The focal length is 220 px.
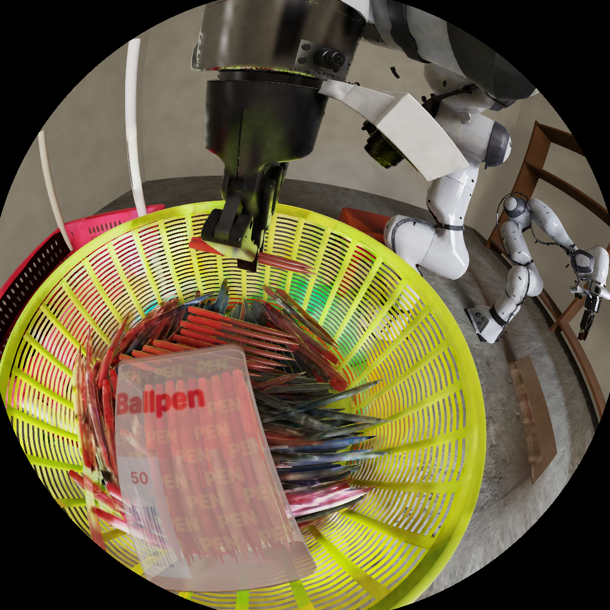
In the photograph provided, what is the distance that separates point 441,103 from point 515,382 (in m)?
1.075

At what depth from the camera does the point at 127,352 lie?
0.633ft

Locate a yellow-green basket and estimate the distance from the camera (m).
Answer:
(423,289), 0.182 m

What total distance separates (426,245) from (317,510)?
0.551m

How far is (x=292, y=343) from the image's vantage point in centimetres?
25.8

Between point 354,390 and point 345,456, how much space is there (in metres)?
0.063

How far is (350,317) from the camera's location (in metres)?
0.272

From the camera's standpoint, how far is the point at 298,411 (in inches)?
7.00

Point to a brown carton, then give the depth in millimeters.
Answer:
(529, 378), 627 millimeters

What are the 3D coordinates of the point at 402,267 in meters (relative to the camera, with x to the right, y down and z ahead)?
(0.098, -0.037, 0.201)

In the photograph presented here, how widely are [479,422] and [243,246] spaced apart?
0.184 metres

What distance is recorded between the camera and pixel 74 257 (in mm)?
139

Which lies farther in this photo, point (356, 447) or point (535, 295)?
point (535, 295)

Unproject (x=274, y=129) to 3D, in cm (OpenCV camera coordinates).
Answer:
(-1.5, -8.9, 8.6)

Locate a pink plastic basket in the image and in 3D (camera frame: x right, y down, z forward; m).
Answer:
[84,226], at (-0.658, -0.235, 0.381)

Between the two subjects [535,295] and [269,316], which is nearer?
[269,316]

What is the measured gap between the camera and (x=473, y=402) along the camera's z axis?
0.103 metres

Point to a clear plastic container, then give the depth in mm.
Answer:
(179, 422), 92 mm

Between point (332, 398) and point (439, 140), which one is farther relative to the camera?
point (332, 398)

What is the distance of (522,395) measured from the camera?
0.561 m

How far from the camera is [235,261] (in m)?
0.301
